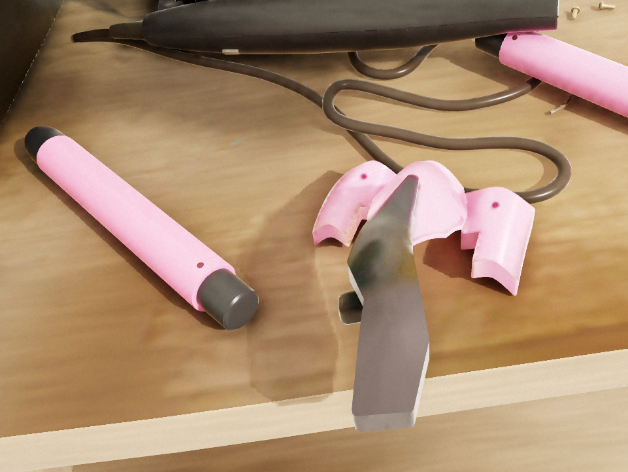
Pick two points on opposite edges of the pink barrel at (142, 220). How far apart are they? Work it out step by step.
True size ≈ 1.9 cm
Edge pixels: (124, 244), (155, 205)
Size in the image = √((155 - 124)² + (244 - 205)²) = 50 px
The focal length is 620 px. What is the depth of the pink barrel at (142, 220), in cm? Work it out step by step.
Depth = focal length · true size / size in the image = 620 · 1.9 / 50 = 23.6 cm
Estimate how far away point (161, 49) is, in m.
0.348
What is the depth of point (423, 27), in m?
0.285
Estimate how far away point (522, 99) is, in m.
0.287
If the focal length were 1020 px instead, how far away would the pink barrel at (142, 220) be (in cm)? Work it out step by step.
Depth = focal length · true size / size in the image = 1020 · 1.9 / 50 = 38.8 cm
